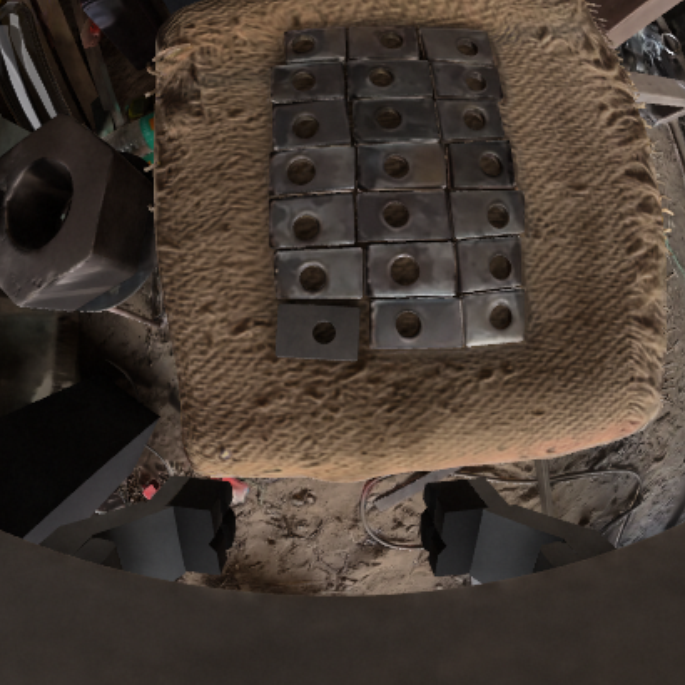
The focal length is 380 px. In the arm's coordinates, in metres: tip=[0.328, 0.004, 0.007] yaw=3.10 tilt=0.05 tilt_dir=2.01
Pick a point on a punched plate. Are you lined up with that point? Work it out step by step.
Punched plate: at (426, 221)
Where the gripper would land: (324, 401)
Gap right in the picture ≈ 0.047 m
Gap up in the picture ≈ 0.084 m
Picture right, in the arm's axes = (cos(yaw), sin(yaw)) = (cos(3.10), sin(3.10)) = (-0.999, 0.042)
Picture up, in the arm's axes = (-sin(yaw), cos(yaw)) = (-0.042, -0.999)
Move = gap right × picture right + gap up × picture up = 0.047 × (-0.999, 0.042) + 0.084 × (-0.042, -0.999) = (-0.050, -0.082) m
Target = tip + move = (0.328, 0.004) + (-0.050, -0.082) = (0.278, -0.078) m
Distance to move = √((-0.050)² + (-0.082)²) = 0.096 m
Lined up (within 0.02 m)? 0.096 ≥ 0.02, so no
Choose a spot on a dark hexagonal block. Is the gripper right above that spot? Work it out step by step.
Dark hexagonal block: at (29, 216)
Where the gripper would land: (324, 401)
Gap right in the picture ≈ -0.260 m
Gap up in the picture ≈ 0.123 m
Picture right, in the arm's axes = (cos(yaw), sin(yaw)) = (cos(3.10), sin(3.10)) = (-0.999, 0.042)
Picture up, in the arm's axes = (-sin(yaw), cos(yaw)) = (-0.042, -0.999)
Move = gap right × picture right + gap up × picture up = -0.260 × (-0.999, 0.042) + 0.123 × (-0.042, -0.999) = (0.255, -0.134) m
Target = tip + move = (0.328, 0.004) + (0.255, -0.134) = (0.583, -0.130) m
Distance to move = √(0.255² + (-0.134)²) = 0.288 m
Lined up (within 0.02 m)? 0.288 ≥ 0.02, so no
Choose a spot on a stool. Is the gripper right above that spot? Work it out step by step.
Stool: at (615, 231)
Where the gripper would land: (324, 401)
Gap right in the picture ≈ 0.153 m
Gap up in the picture ≈ 0.088 m
Picture right, in the arm's axes = (cos(yaw), sin(yaw)) = (cos(3.10), sin(3.10)) = (-0.999, 0.042)
Picture up, in the arm's axes = (-sin(yaw), cos(yaw)) = (-0.042, -0.999)
Move = gap right × picture right + gap up × picture up = 0.153 × (-0.999, 0.042) + 0.088 × (-0.042, -0.999) = (-0.157, -0.081) m
Target = tip + move = (0.328, 0.004) + (-0.157, -0.081) = (0.171, -0.077) m
Distance to move = √((-0.157)² + (-0.081)²) = 0.177 m
Lined up (within 0.02 m)? 0.177 ≥ 0.02, so no
